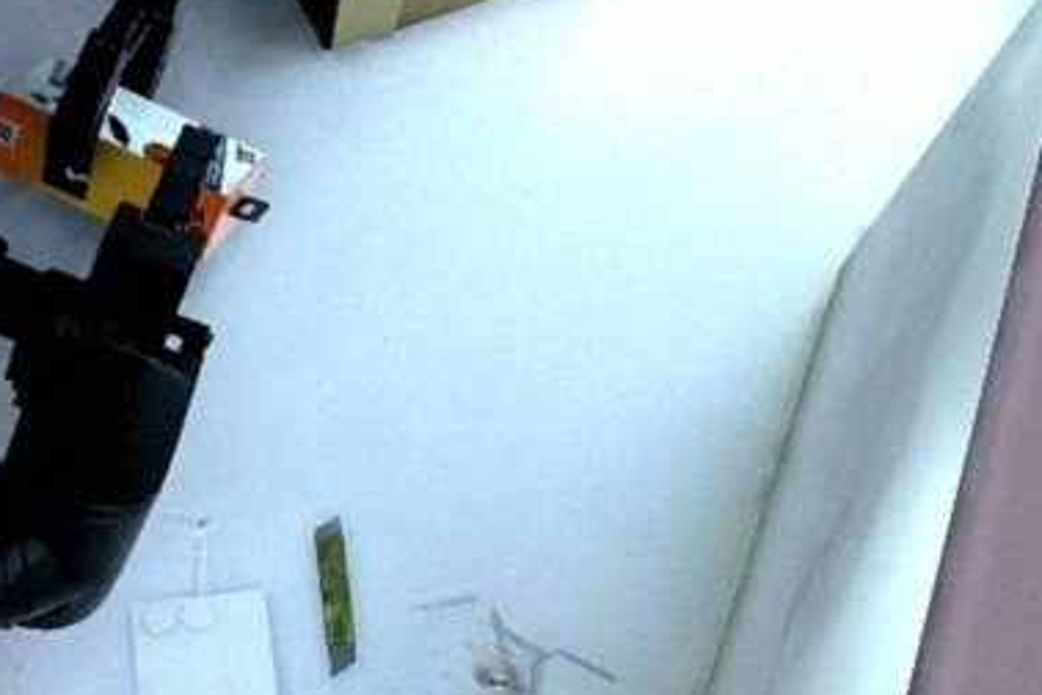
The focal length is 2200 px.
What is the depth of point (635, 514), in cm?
143.8
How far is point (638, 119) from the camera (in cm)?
160.2
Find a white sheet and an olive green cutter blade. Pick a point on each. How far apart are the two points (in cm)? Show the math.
White sheet: pixel (183, 679), depth ≈ 132.6 cm
Olive green cutter blade: pixel (329, 588), depth ≈ 137.0 cm
Gap in the image plane ≈ 9.7 cm
Depth gap = 137.0 - 132.6 = 4.4 cm
Straight-line distance = √(gap in the image plane² + depth gap²) = √(9.7² + 4.4²) = 10.7 cm
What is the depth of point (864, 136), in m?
1.630
